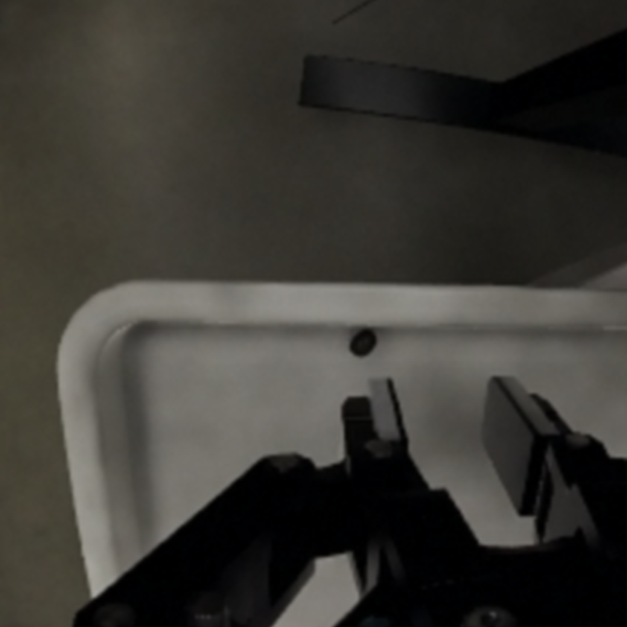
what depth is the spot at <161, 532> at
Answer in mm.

225 mm.

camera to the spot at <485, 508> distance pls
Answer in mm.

223 mm.

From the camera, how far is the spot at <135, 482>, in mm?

215 mm.

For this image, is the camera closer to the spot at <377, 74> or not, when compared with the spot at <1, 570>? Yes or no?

Yes.

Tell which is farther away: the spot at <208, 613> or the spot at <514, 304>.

The spot at <514, 304>.

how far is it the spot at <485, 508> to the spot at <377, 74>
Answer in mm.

715 mm.

